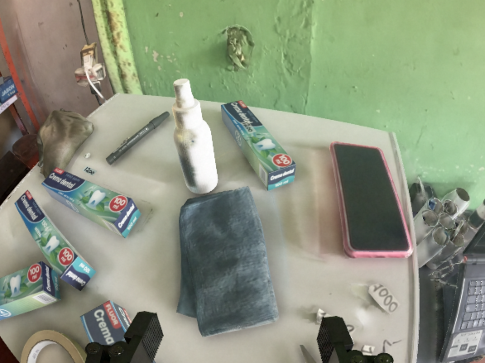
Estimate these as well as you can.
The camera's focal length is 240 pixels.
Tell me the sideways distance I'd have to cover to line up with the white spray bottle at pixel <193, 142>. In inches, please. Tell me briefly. Estimate: 2.3 inches left.
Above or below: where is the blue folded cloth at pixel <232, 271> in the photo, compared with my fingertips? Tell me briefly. The blue folded cloth at pixel <232, 271> appears above the fingertips in the photo.
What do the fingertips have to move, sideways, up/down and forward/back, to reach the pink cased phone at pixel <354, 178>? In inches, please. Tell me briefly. I'd say 5.4 inches right, 0.5 inches up and 8.5 inches forward.
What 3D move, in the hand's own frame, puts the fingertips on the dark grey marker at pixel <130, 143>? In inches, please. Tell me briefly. It's 8.1 inches left, 2.1 inches up and 11.4 inches forward.
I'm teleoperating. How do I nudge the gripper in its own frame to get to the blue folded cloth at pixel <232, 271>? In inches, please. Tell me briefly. Move 0.6 inches left, 1.8 inches down and 4.3 inches forward.
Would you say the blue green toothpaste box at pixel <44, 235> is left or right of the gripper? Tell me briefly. Confirmed: left.
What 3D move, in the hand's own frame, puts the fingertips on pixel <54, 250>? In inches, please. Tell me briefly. Move 8.5 inches left, 1.7 inches down and 3.6 inches forward.
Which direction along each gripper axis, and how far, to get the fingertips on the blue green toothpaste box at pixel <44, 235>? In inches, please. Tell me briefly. Go 9.6 inches left, 1.3 inches down and 4.1 inches forward.
